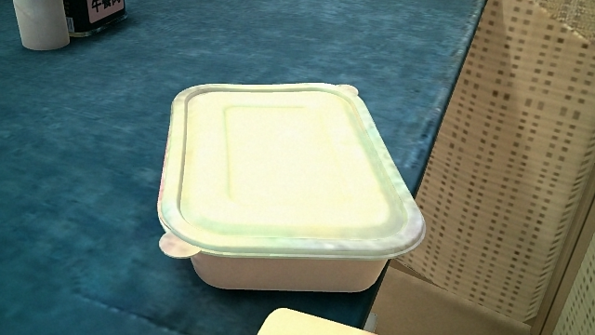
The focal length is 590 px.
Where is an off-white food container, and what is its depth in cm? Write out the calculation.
Position in the image: (356, 201)
Endpoints: (164, 169), (398, 172)
Apparent size = sqrt((398 - 164)**2 + (172 - 169)**2) = 234 px
Real size ~ 13.8 cm
Depth = focal length * real size / apparent size = 590 * 13.8 / 234 = 34.8 cm
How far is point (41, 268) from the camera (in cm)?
34.0
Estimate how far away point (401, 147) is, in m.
0.482
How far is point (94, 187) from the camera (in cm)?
41.1
